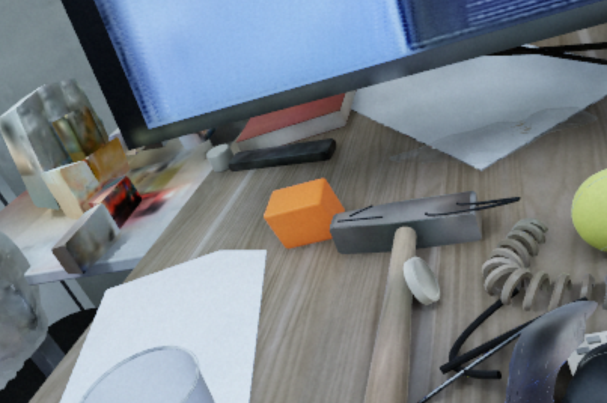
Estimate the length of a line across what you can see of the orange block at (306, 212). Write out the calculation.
Physical size: about 9.0 cm
Edges: (268, 223), (341, 204)
Apparent size = sqrt((341 - 268)^2 + (223 - 204)^2) = 75 px
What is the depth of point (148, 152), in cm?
134.2
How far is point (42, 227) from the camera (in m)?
1.162
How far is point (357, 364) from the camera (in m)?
0.473
